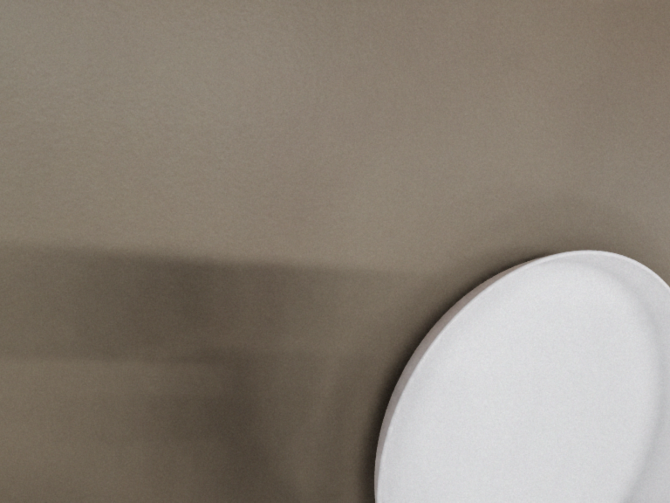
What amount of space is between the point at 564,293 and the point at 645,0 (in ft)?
0.447

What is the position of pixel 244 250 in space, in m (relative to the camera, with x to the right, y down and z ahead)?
(-0.032, 0.000, 0.174)

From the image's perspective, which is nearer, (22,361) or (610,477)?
(22,361)

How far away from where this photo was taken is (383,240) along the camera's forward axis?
193mm

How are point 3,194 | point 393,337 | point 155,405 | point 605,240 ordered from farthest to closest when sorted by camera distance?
point 605,240 > point 393,337 > point 155,405 > point 3,194

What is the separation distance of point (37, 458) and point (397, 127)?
169 millimetres

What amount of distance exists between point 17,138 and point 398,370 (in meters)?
0.157

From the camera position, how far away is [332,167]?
181 millimetres

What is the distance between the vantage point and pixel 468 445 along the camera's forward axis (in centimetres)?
22.2

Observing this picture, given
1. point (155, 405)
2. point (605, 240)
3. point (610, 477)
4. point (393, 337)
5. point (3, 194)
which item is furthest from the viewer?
point (610, 477)

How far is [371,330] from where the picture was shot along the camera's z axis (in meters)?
0.197

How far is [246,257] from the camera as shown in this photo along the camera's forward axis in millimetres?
175

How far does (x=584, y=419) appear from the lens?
0.806 feet

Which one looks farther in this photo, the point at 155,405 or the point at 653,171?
the point at 653,171

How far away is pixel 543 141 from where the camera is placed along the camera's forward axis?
0.697ft

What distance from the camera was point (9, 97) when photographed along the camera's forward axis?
0.468ft

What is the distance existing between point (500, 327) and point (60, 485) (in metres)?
0.178

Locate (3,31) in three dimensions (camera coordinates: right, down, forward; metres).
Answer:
(-0.094, -0.062, 0.140)

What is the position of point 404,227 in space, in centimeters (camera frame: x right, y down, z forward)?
(2.8, -0.9, 19.5)

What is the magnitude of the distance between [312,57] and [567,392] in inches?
7.63

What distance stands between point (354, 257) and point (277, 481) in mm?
93

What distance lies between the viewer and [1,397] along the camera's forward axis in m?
0.154

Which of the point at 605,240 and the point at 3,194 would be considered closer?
the point at 3,194
